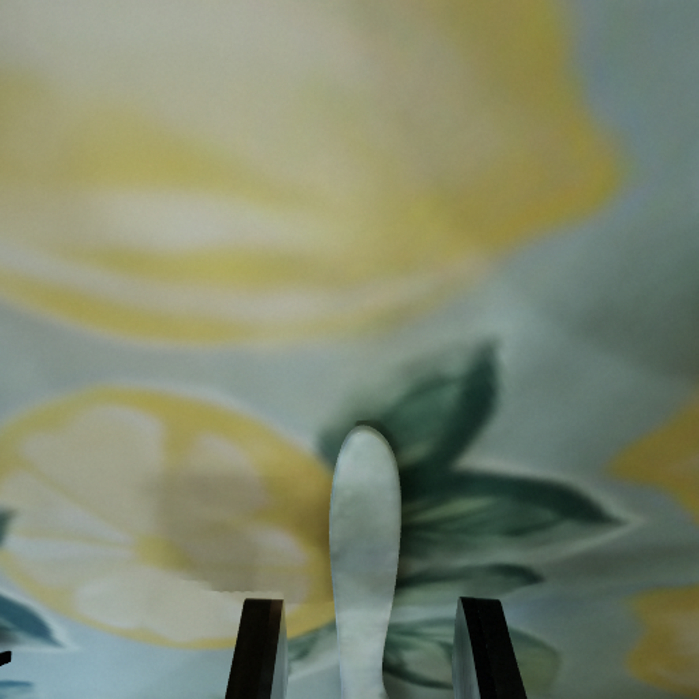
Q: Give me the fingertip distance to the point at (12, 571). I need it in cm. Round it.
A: 7 centimetres
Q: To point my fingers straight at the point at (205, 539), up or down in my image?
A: up
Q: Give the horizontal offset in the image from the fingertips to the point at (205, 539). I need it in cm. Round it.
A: 3 centimetres to the left
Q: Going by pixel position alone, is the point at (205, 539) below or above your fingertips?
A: above
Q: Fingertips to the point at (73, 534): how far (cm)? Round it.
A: 6 centimetres
